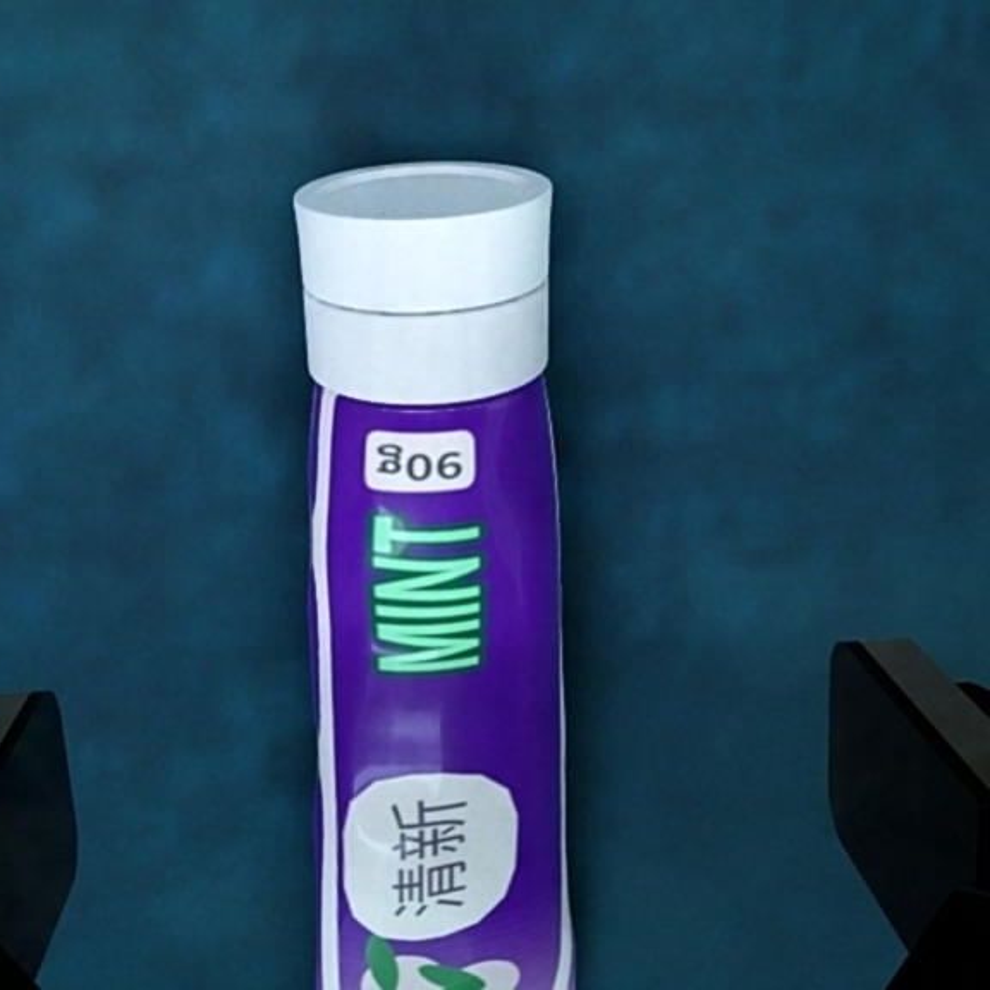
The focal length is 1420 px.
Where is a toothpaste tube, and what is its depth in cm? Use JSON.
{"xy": [396, 336], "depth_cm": 17.6}
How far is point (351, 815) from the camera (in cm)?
21.3
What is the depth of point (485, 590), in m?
0.193
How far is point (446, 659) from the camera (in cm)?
19.7
